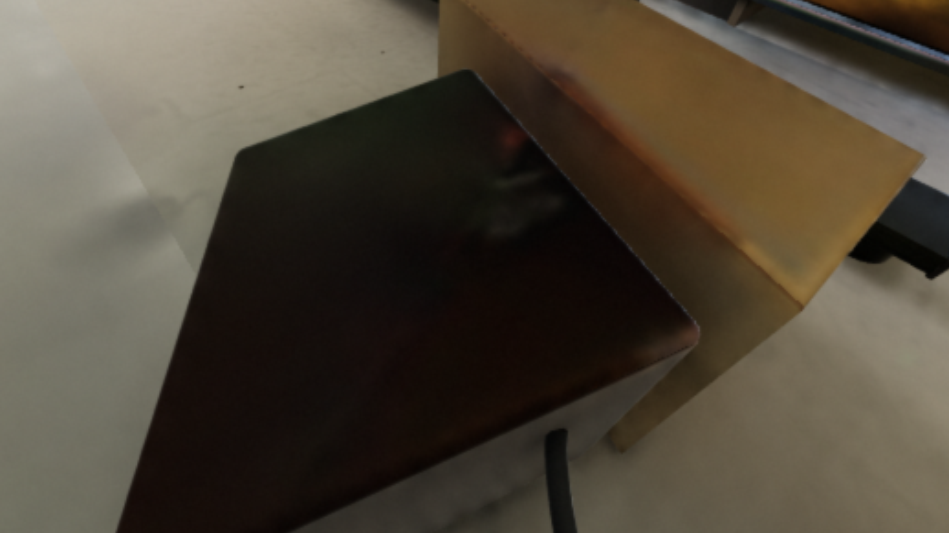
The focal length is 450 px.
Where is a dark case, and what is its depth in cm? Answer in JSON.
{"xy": [444, 250], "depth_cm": 12.8}
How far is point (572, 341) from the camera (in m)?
0.11
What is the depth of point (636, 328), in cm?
11.6
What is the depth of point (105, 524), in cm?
17.3
